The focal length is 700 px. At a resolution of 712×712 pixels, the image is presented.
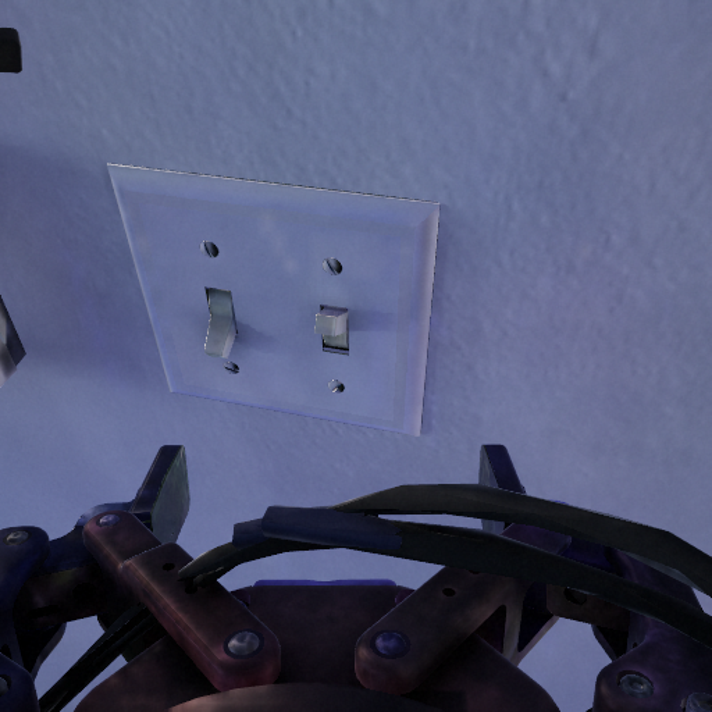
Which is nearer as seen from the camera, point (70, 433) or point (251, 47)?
point (251, 47)

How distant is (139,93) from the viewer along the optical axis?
0.222m

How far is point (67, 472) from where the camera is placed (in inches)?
15.61

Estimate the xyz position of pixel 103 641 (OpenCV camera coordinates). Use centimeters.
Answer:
(-5.1, 5.8, 14.3)

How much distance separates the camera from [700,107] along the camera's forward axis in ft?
0.608

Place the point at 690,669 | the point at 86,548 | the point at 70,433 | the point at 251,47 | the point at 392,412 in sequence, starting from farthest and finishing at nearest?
the point at 70,433, the point at 392,412, the point at 251,47, the point at 86,548, the point at 690,669

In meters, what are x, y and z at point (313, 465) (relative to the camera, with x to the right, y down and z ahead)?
(-0.020, 0.052, 0.335)

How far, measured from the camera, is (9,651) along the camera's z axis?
0.140m

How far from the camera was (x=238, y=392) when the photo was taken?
30.3 cm

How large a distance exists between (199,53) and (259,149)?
1.29 inches

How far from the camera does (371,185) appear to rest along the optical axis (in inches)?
8.84

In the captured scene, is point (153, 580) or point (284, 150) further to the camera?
point (284, 150)

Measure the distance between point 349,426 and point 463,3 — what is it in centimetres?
17.9

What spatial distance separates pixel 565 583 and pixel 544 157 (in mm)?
137

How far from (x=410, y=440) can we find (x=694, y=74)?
177 millimetres

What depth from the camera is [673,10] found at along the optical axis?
17.2 centimetres

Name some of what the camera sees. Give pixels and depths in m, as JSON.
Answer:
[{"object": "light switch toggle", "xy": [224, 313], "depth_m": 0.273}]

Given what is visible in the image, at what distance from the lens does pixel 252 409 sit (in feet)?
1.041
